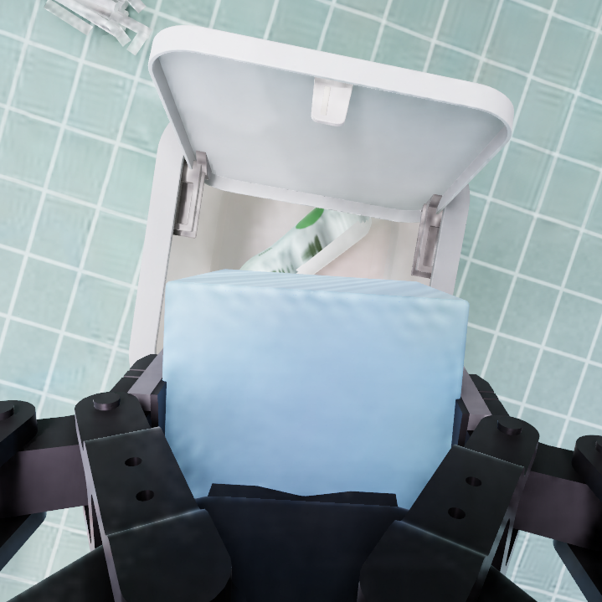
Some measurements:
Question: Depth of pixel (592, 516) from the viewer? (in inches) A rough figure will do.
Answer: About 4 inches.

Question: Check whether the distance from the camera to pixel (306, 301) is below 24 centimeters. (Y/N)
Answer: Y.

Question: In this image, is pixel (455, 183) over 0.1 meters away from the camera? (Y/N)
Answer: Y.

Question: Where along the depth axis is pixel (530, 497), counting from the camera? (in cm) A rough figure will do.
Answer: About 10 centimeters.

